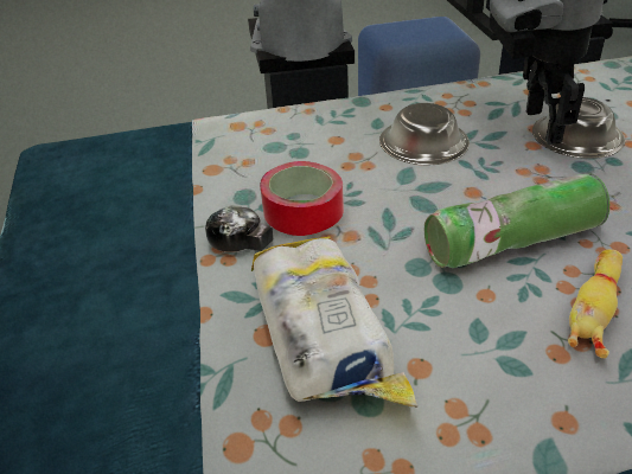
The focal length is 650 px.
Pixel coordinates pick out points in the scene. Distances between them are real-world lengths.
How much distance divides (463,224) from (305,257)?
0.173 metres

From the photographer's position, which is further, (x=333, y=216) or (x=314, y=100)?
(x=314, y=100)

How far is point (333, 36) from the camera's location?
3.788 ft

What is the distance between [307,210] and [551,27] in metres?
0.365

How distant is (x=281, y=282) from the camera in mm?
659

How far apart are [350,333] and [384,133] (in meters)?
0.449

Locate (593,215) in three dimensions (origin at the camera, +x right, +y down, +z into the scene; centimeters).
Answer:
(31.6, -2.5, 73.2)

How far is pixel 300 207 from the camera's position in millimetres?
762

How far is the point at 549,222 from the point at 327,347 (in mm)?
304

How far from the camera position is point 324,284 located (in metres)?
0.649

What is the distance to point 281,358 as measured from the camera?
0.593 meters

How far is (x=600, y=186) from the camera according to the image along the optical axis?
73.4 centimetres

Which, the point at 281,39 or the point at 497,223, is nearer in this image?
the point at 497,223

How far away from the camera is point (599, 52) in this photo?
4.051ft

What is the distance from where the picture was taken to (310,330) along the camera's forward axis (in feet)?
1.969

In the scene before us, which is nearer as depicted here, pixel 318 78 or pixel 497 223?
pixel 497 223

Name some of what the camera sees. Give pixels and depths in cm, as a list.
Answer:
- red tape roll [300,217]: 77.0 cm
- yellow rubber chicken [583,324]: 62.6 cm
- green chips can [502,228]: 70.4 cm

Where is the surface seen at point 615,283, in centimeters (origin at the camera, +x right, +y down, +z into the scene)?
(31.7, 5.0, 67.8)
